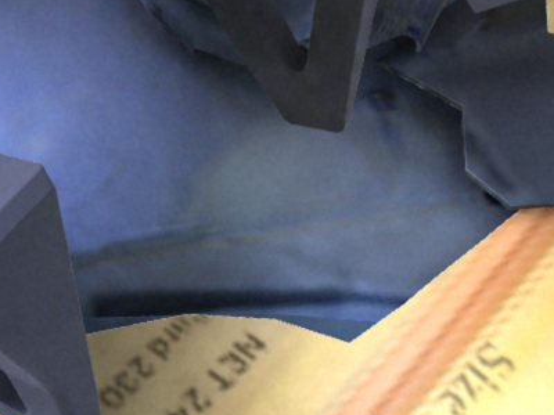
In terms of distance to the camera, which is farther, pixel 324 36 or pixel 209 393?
pixel 209 393

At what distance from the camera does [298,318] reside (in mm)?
288

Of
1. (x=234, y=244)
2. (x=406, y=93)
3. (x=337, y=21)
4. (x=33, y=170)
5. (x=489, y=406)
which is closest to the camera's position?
(x=33, y=170)

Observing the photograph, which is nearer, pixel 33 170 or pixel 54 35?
pixel 33 170

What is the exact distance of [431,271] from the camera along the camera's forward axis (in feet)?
1.00

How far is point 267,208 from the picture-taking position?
1.035 ft

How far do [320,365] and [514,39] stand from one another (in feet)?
0.38

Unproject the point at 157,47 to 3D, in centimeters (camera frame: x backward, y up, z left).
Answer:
(-35.0, 4.3, 3.2)

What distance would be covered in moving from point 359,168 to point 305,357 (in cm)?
6.2

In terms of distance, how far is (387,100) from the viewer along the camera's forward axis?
0.34 m

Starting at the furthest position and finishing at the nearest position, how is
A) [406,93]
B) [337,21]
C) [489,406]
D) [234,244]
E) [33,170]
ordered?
[406,93] > [234,244] > [489,406] > [337,21] > [33,170]

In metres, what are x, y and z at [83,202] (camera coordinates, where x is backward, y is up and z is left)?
(-0.316, 0.001, 0.047)

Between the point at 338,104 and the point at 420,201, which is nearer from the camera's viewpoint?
the point at 338,104

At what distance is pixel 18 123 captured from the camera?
332 millimetres

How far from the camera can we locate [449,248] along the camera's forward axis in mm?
309

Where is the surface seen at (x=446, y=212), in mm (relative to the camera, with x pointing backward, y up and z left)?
(-316, -1, -41)

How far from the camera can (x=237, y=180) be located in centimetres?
32.1

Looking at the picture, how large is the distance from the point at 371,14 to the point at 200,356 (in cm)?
8.5

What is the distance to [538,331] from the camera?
0.29m

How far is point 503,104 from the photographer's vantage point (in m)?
0.33

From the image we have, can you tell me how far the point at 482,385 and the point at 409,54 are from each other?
0.332 feet

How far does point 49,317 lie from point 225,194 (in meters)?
0.15

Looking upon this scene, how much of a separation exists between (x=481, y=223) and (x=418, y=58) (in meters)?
0.05
